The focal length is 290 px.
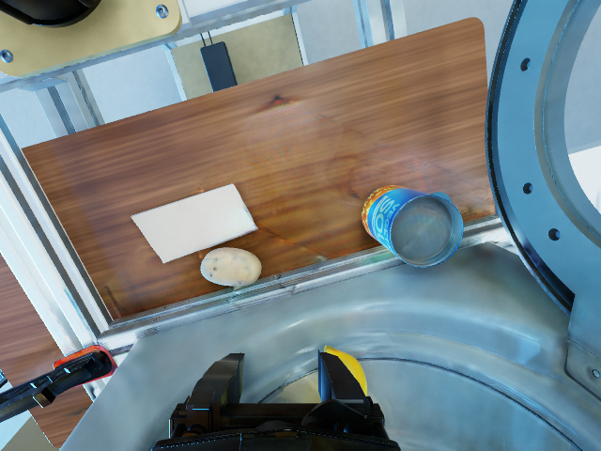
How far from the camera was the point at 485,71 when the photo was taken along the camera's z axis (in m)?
0.30

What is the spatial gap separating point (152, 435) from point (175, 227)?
0.19 metres

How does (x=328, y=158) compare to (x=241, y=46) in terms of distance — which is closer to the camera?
(x=328, y=158)

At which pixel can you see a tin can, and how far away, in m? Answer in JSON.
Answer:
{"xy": [380, 209], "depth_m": 0.278}

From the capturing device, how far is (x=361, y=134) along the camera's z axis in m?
0.30

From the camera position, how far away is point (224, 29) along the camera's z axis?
795 mm

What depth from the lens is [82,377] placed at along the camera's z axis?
0.913 ft

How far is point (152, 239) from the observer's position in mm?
310

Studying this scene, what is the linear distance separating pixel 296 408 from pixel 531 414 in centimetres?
15.0

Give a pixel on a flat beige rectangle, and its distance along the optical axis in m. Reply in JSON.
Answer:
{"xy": [226, 217], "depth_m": 0.311}

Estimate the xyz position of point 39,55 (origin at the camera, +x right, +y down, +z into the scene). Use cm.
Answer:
(-19.4, -12.6, 20.9)

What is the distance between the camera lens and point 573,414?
165 mm

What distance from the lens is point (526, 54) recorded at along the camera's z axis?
0.598 ft

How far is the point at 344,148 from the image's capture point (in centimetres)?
30.8

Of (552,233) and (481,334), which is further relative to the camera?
(481,334)

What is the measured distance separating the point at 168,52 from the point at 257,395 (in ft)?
2.94

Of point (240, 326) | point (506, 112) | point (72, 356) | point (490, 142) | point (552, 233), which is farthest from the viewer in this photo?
point (72, 356)

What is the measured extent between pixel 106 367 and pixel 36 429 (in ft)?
1.19

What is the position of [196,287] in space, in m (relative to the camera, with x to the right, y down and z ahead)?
(-0.121, 0.071, 0.333)

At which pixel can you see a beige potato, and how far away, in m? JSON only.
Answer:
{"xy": [235, 262], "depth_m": 0.298}
